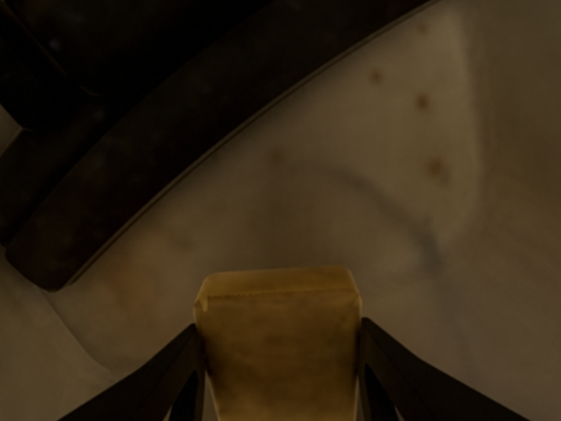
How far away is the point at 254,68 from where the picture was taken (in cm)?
13.5

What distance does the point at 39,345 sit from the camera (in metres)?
0.158

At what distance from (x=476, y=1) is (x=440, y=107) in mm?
60

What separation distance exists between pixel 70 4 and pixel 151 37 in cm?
3.0

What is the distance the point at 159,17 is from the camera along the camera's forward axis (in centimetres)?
10.6

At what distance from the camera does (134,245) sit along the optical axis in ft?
0.559

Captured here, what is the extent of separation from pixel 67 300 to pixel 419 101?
205mm

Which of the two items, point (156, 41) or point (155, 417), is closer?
point (155, 417)

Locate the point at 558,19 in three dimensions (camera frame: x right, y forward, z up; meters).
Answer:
(0.105, 0.107, 0.080)

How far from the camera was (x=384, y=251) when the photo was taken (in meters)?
0.203

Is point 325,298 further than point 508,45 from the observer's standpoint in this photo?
No

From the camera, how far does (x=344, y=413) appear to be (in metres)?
0.111

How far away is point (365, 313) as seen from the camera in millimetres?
189

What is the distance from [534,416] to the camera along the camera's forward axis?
0.106m

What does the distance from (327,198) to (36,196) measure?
0.440 ft

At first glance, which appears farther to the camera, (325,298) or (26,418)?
(26,418)

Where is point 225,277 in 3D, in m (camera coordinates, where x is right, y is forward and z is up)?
(-0.017, 0.114, -0.020)

